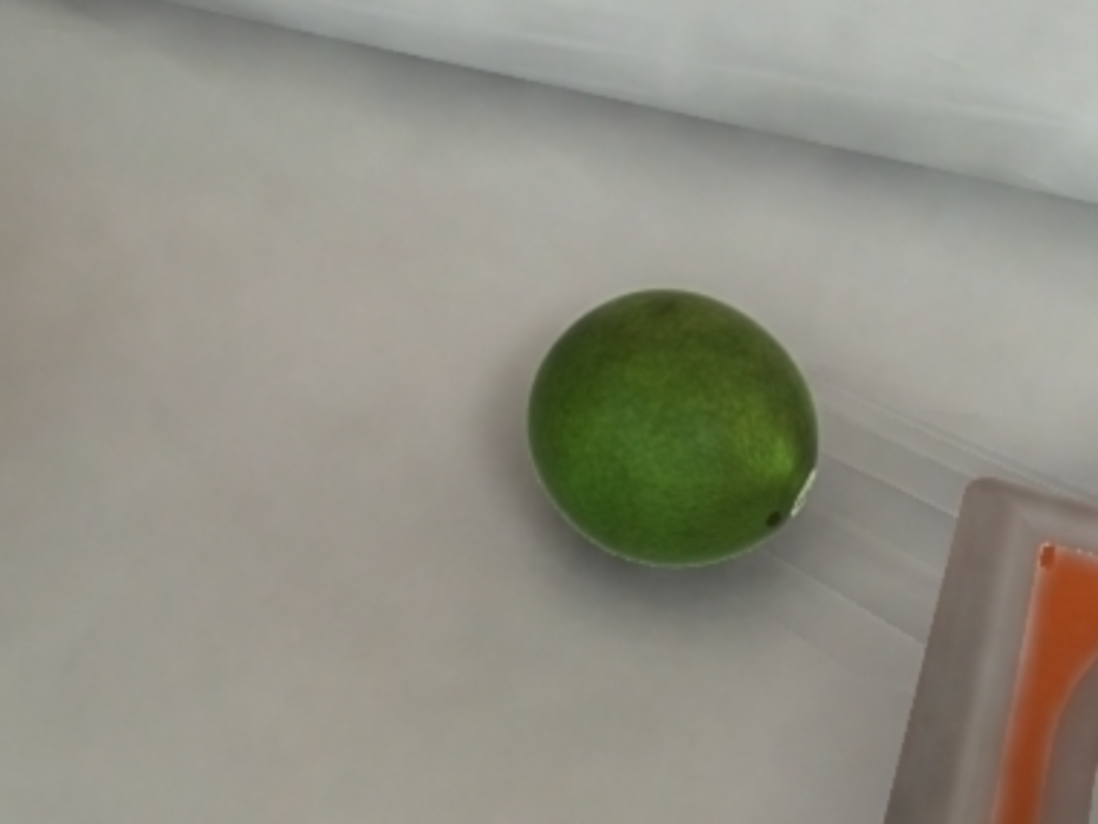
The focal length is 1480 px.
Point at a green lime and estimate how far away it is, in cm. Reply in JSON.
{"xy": [657, 446], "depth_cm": 28.5}
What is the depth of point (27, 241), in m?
0.393
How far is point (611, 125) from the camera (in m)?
0.454
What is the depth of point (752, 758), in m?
0.286
